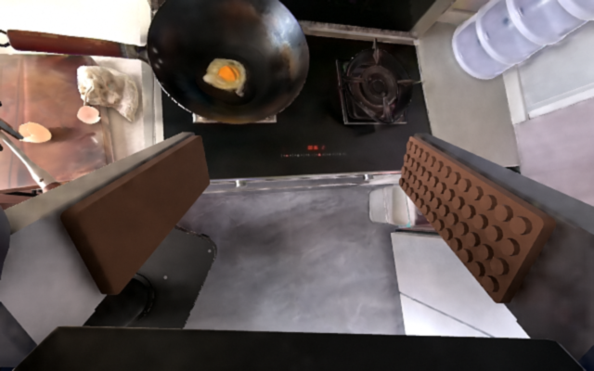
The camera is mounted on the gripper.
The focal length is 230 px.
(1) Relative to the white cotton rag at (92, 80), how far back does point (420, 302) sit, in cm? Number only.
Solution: 81.3
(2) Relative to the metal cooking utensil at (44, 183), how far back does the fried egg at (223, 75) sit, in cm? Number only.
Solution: 25.0
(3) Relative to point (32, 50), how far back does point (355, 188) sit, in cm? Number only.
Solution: 118.7
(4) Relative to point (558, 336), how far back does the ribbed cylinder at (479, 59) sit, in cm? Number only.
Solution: 81.2
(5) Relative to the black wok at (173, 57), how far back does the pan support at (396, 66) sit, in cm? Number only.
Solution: 24.1
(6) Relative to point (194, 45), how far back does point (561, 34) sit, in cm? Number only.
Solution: 12.1
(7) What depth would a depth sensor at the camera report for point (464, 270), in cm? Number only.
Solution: 106.3
